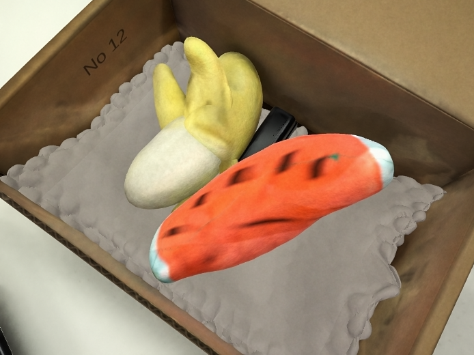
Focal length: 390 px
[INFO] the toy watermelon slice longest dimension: 128mm.
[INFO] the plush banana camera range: 232mm.
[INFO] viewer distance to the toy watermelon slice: 194mm.
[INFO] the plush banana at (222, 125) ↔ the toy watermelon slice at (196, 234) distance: 70mm.
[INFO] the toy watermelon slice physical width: 52mm.
